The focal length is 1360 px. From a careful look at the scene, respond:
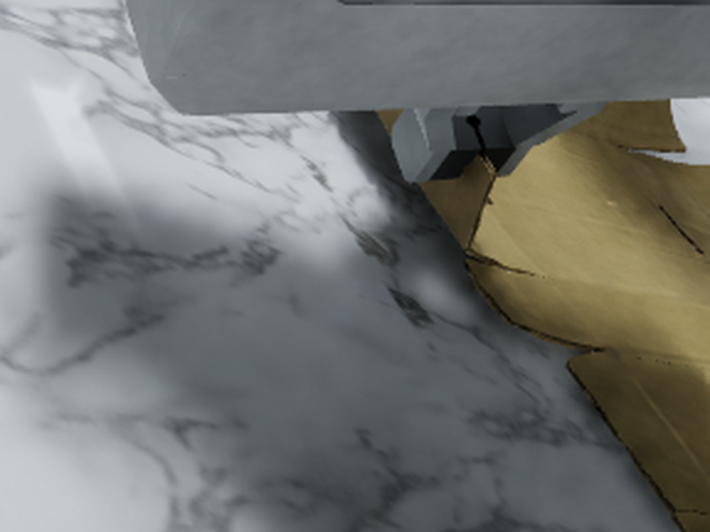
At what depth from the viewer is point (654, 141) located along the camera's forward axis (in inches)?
20.99

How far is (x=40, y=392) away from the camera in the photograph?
0.24m

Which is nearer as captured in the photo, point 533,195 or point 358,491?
point 358,491

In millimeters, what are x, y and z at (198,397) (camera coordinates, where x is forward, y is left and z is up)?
(260, 30, -25)

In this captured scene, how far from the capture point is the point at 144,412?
0.811 ft

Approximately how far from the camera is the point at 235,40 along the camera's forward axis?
264mm

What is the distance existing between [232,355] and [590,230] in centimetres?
19.4

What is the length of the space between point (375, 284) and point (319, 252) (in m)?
0.02

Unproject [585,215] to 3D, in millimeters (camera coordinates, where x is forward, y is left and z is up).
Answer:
(448, -76, 17)

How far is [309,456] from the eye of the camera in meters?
0.26

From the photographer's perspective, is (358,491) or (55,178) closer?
(358,491)

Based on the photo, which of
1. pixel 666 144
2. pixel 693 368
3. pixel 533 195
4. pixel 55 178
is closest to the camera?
pixel 55 178

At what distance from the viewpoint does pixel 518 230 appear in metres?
0.41

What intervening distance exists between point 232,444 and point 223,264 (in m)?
0.06

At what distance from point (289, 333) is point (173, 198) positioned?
0.05 meters

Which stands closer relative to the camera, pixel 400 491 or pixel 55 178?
pixel 400 491

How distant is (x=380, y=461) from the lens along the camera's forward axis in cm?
27.5

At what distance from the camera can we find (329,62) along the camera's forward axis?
0.28 meters

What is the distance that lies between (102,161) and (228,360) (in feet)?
0.22

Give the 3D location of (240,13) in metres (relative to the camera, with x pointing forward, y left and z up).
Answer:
(0.257, 0.022, 0.048)

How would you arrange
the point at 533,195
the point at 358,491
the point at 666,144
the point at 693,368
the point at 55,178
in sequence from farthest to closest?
the point at 666,144
the point at 533,195
the point at 693,368
the point at 55,178
the point at 358,491

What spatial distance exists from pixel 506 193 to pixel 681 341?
0.07 meters

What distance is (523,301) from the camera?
0.37 metres
